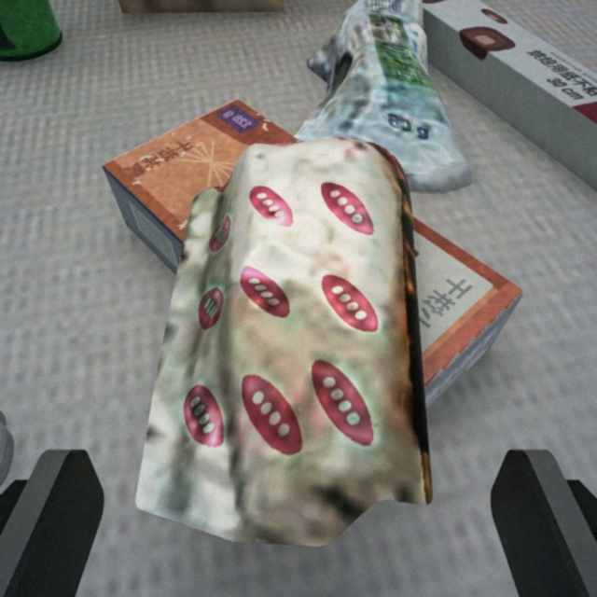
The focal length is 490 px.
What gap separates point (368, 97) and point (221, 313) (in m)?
0.218

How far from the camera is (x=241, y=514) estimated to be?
0.145 metres

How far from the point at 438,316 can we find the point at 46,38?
405mm

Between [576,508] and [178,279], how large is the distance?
6.33 inches

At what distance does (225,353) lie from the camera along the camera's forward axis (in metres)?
0.164

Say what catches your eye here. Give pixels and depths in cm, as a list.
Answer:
- snack packet [279, 455]: 14.9 cm

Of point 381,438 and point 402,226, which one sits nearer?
point 381,438

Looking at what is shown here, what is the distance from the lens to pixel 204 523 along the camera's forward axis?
0.475 ft

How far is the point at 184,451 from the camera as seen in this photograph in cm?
15.7

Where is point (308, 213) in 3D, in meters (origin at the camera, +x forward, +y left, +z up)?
(0.188, -0.004, 0.033)

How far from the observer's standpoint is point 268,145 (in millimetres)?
209

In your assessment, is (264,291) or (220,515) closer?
(220,515)

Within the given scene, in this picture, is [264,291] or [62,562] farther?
[264,291]

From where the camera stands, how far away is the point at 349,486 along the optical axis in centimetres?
14.3

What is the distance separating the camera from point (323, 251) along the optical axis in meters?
0.180

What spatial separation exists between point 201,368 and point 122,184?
0.127m

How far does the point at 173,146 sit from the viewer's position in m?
0.265

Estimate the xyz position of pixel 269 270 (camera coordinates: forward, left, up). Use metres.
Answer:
(0.178, 0.011, 0.010)
